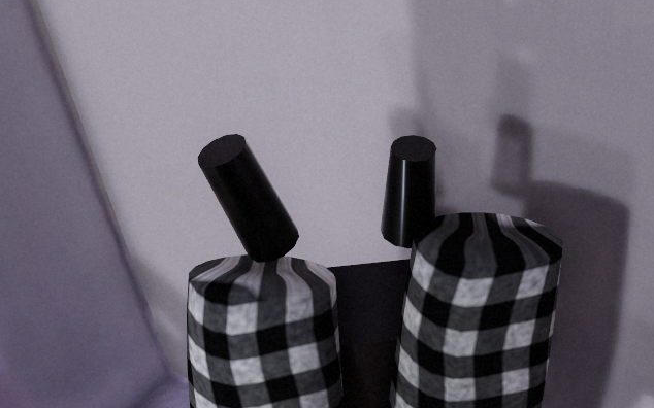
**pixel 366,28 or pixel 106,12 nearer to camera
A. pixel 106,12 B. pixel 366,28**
B

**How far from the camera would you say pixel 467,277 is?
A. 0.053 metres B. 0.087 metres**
B

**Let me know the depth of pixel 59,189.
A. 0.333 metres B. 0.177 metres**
B

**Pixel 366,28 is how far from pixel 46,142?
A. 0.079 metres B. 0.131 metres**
A

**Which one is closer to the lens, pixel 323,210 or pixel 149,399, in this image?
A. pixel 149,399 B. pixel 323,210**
B

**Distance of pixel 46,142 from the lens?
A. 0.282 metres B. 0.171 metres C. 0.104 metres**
B

